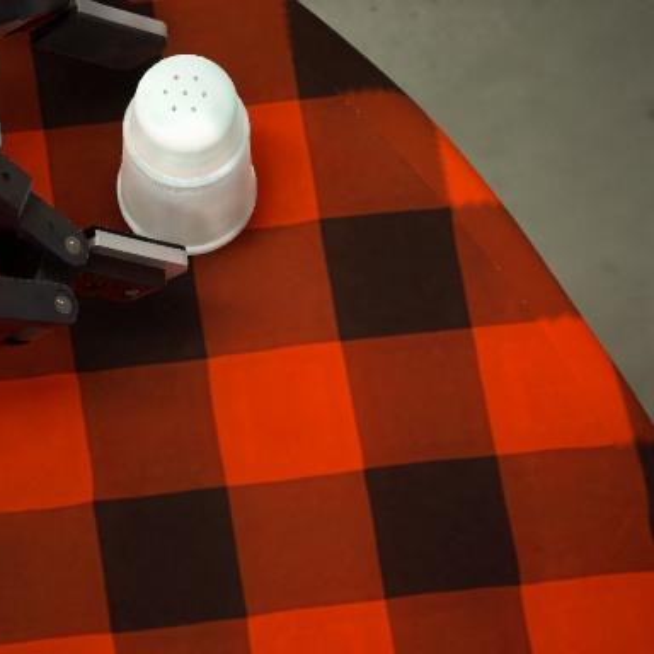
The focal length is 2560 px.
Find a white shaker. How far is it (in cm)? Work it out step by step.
Location: (203, 125)
Opposite edges: (122, 154), (250, 154)
Size in the image = 250 - 122 = 128 px
Real size ≈ 3.7 cm
Depth = focal length * real size / size in the image = 2560 * 3.7 / 128 = 74.0 cm
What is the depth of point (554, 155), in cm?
159.5
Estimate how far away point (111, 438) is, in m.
0.765
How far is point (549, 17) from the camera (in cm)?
162.7
